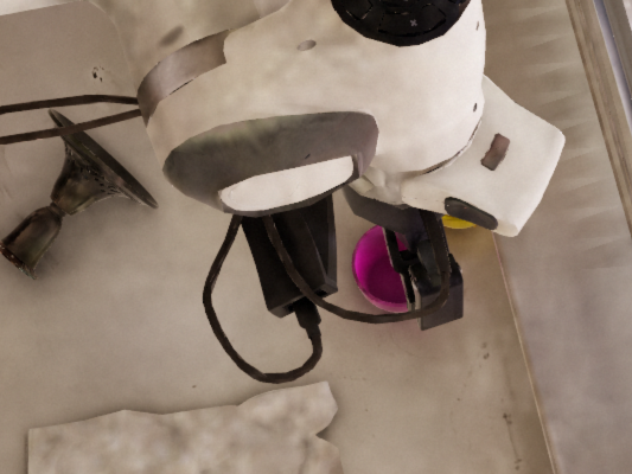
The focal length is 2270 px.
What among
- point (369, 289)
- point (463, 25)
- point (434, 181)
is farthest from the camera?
point (369, 289)

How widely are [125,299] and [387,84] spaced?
0.41 meters

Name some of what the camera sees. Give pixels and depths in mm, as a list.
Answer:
- dark metal candle holder (76, 167): 1436 mm

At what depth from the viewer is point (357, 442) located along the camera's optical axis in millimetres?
1424

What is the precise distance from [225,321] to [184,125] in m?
0.36

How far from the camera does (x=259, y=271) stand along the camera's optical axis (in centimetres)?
123.4

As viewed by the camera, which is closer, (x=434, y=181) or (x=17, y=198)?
(x=434, y=181)

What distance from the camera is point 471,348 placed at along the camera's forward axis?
1.45 metres

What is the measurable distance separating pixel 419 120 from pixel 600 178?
294 millimetres

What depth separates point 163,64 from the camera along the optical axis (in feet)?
3.70

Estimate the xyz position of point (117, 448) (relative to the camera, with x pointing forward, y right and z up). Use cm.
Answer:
(141.3, -12.3, -13.2)

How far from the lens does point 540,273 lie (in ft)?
4.54

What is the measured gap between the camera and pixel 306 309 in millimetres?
1226

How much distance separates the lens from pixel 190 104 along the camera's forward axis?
1115mm

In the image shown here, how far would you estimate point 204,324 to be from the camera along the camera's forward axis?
1.46 metres

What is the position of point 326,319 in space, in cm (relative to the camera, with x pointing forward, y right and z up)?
(145.7, 0.7, -5.3)

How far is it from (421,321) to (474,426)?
124mm

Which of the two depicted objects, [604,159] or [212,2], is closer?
[212,2]
